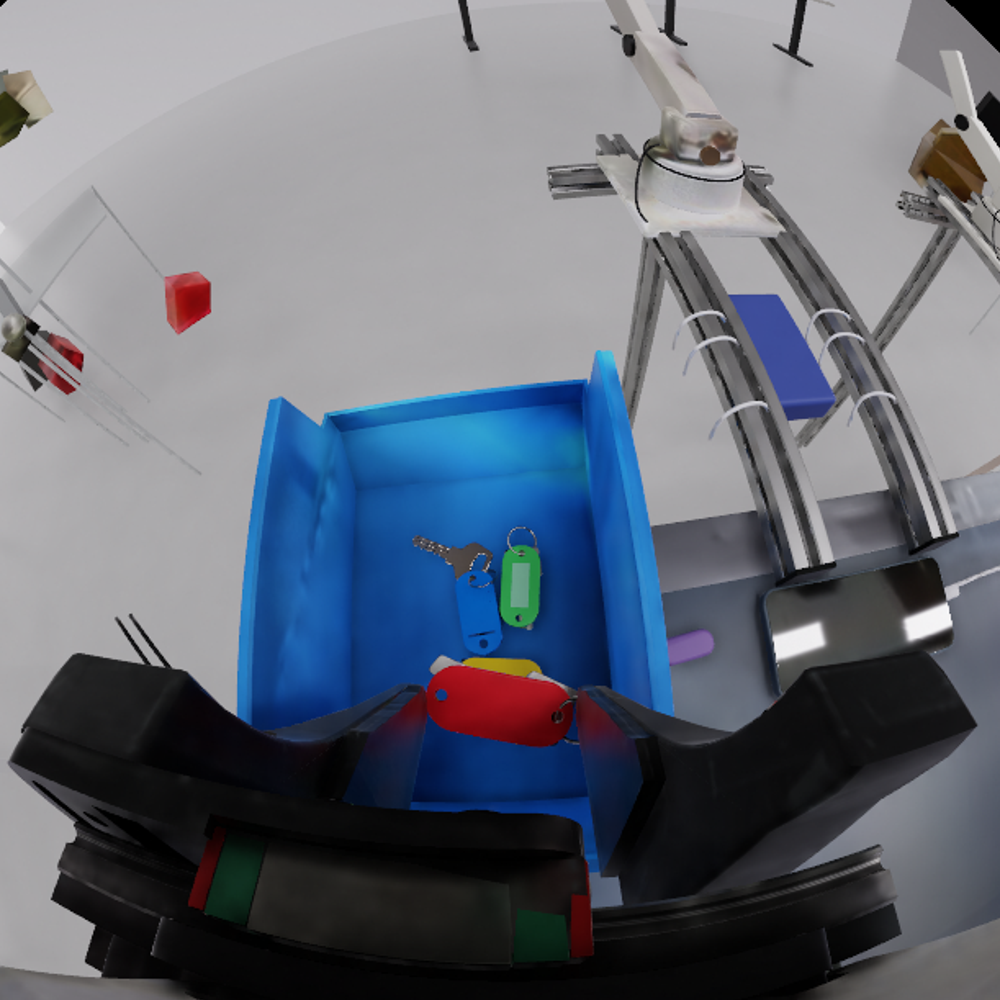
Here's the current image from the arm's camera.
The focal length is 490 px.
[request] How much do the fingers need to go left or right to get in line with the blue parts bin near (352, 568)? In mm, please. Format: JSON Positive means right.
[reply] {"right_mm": -91}
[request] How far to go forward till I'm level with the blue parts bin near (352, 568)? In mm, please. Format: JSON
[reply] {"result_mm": 137}
